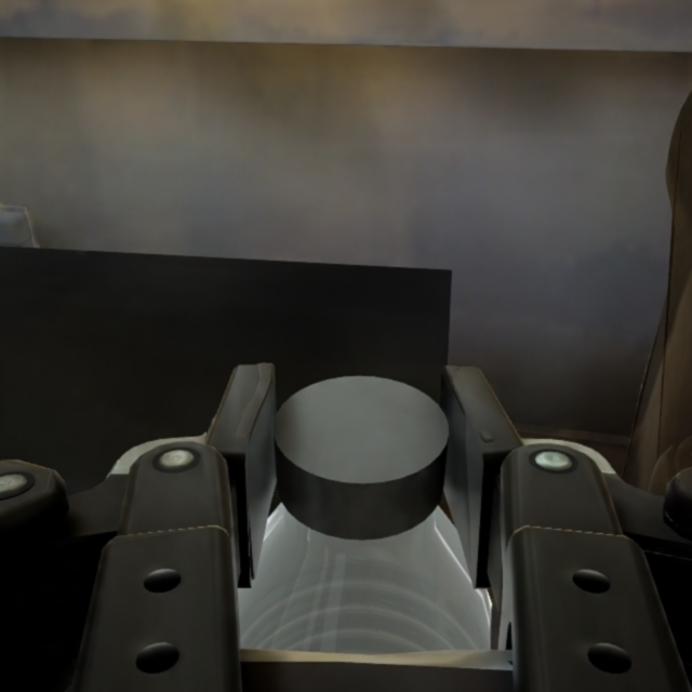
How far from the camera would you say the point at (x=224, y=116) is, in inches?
Approx. 33.1 inches
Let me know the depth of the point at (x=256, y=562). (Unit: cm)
Approx. 10.8 centimetres
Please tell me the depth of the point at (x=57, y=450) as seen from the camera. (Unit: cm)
Approx. 46.7 centimetres
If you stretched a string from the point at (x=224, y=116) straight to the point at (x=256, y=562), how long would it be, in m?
Approx. 0.800 metres
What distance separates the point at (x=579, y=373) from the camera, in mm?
Approx. 916 millimetres
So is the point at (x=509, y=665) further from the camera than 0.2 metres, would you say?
Nope
